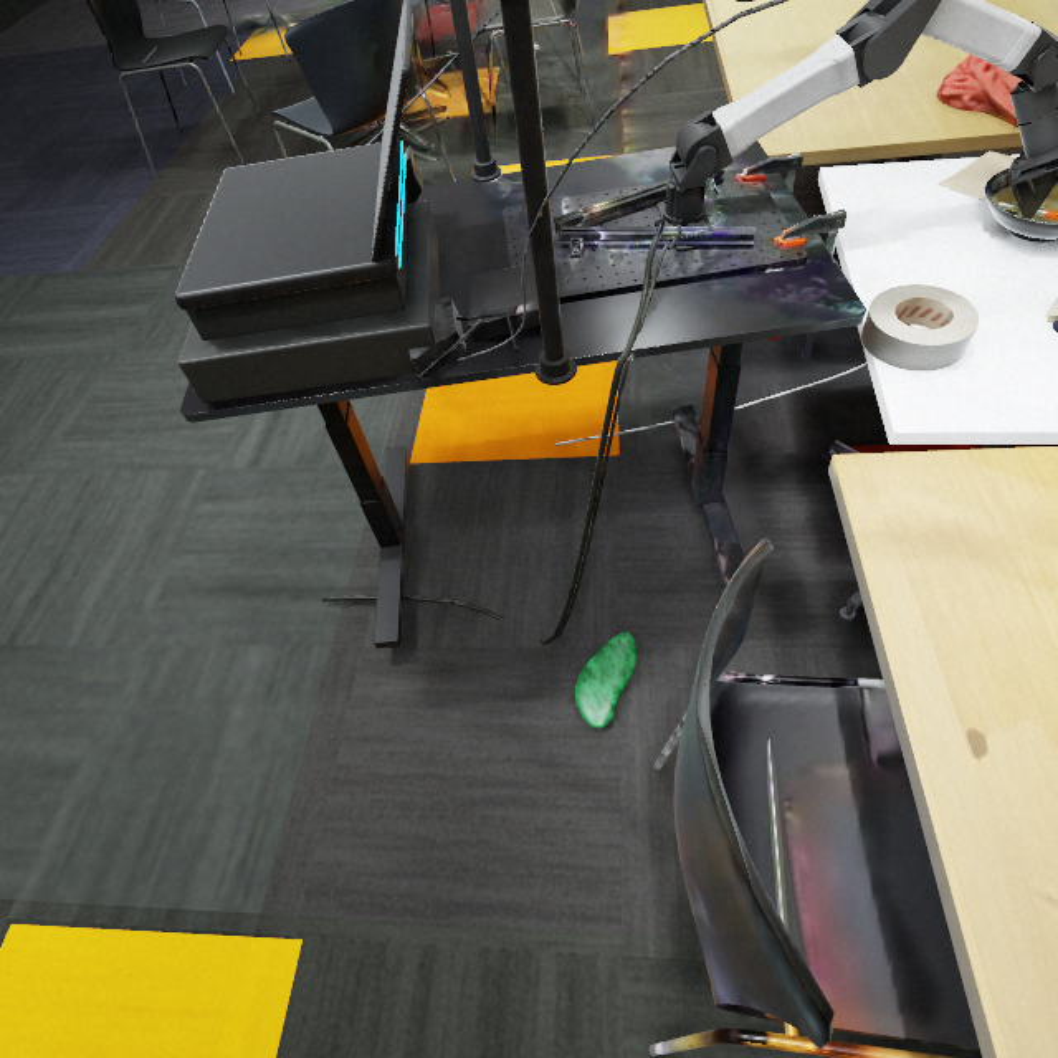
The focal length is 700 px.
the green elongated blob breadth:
9.8 centimetres
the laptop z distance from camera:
98.4 centimetres
